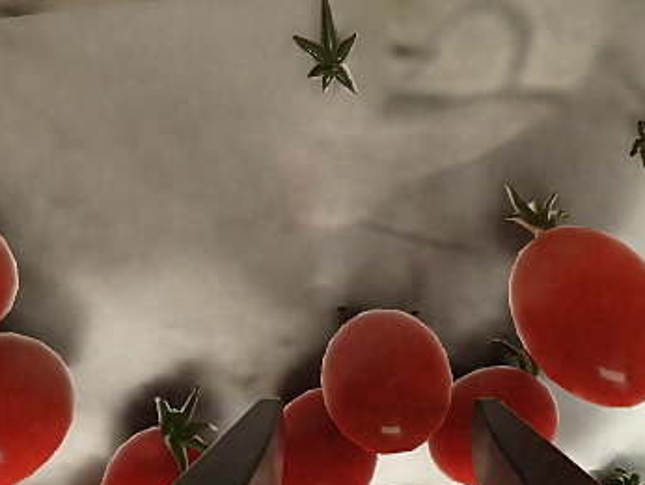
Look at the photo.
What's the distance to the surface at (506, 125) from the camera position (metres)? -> Looks like 0.128 metres.
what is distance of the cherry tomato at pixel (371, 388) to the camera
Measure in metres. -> 0.122 metres or so.
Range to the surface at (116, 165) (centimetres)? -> Roughly 12.1 centimetres.
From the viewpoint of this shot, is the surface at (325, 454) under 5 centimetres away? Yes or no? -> no
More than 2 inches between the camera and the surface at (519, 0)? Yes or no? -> yes
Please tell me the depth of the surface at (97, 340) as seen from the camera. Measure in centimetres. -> Estimated at 13.8 centimetres.
